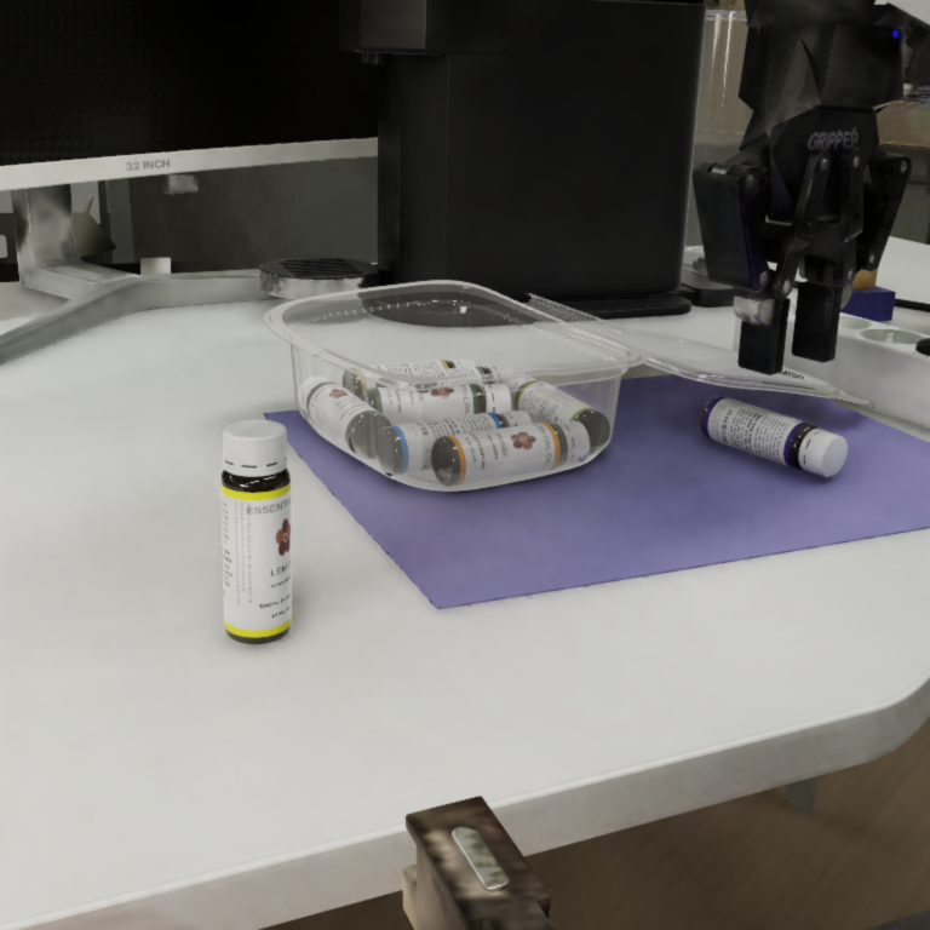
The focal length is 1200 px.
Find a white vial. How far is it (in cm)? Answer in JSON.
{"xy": [765, 431], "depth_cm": 60.8}
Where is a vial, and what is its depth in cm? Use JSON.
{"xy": [256, 615], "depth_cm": 42.0}
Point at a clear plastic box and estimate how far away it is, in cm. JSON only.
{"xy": [516, 429], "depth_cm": 55.8}
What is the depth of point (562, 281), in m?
0.922
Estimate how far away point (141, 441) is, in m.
0.629
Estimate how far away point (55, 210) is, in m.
0.964
